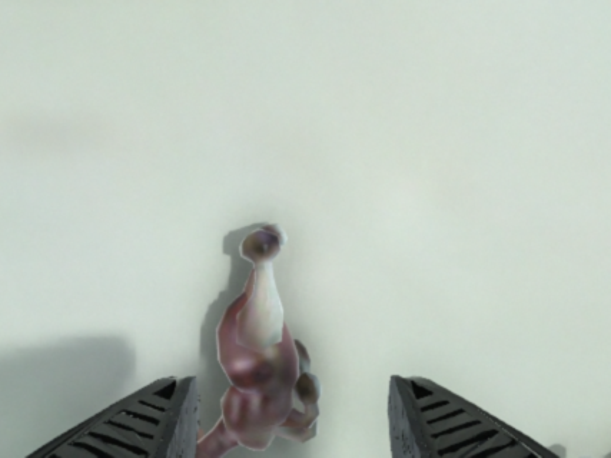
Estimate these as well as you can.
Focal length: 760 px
What's the distance to the point at (x=233, y=351) from the camera position? (in centimeters)
Answer: 13.6
So how far away from us is the point at (x=417, y=442) in this picture? (in centimeters)
Answer: 9.7
What is the distance between the camera and the point at (x=149, y=438)? (in centimeters)
Answer: 9.8
Compute the depth of the point at (x=259, y=324) in camera coordinates. (in centimeters)
Answer: 13.3
What distance is the point at (x=82, y=441) from the camera at? (in centimeters)
Answer: 9.7
